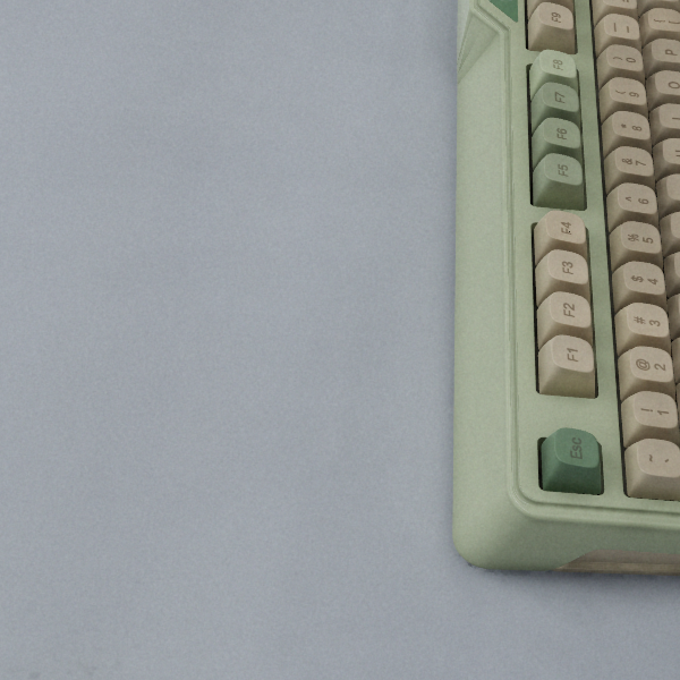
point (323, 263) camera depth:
58.5cm
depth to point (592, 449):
48.2cm
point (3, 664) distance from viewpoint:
47.9cm
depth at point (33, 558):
50.4cm
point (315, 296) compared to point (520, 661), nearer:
point (520, 661)
